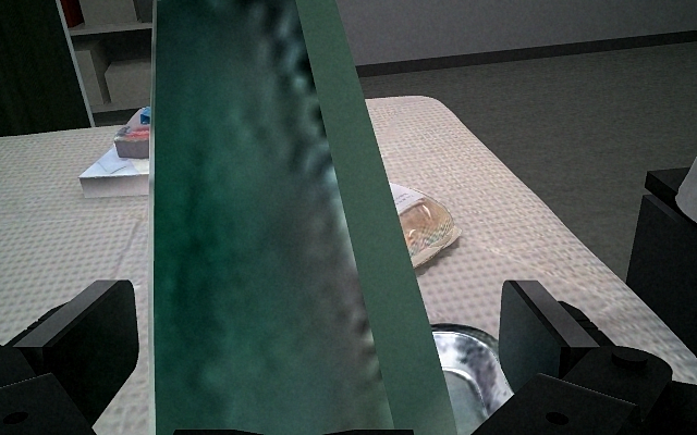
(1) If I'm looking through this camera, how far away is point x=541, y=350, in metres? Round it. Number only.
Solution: 0.11
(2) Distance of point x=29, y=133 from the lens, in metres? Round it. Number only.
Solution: 1.31
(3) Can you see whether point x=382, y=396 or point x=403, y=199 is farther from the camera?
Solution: point x=403, y=199
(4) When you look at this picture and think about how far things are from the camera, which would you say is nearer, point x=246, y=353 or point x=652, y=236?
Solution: point x=246, y=353
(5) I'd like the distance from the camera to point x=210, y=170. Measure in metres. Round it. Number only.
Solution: 0.10
